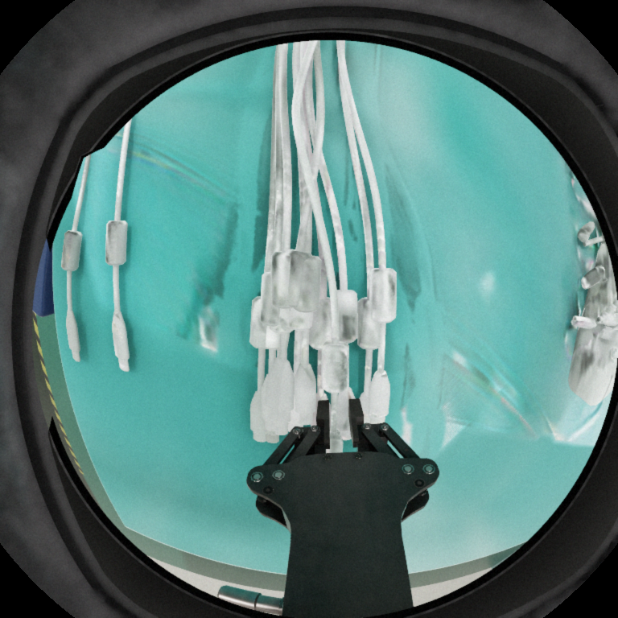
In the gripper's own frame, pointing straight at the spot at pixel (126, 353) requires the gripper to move up.
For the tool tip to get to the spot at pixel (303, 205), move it 2 cm left, 13 cm up and 1 cm forward.
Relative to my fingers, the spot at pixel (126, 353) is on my left.
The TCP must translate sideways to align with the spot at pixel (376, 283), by 2 cm right.
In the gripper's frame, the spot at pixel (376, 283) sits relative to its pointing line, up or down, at 8 cm up.
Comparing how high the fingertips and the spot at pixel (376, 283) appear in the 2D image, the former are lower.
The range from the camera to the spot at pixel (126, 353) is 18 cm.
